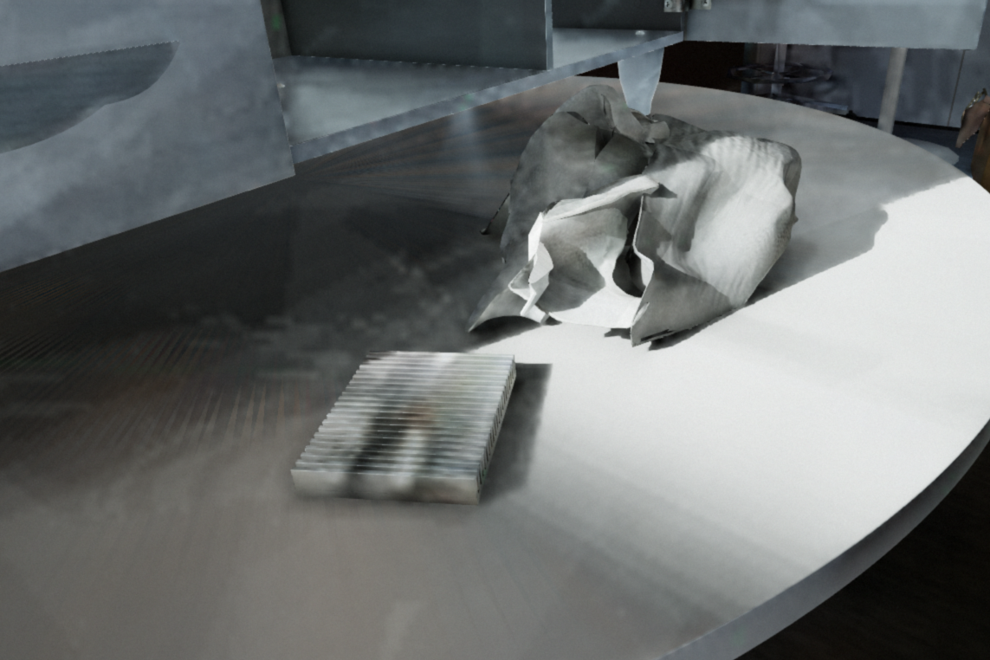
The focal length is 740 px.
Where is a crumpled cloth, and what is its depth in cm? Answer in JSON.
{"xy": [658, 193], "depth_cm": 33.9}
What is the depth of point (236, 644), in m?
0.192
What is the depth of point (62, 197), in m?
0.266
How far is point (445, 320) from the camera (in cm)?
35.2
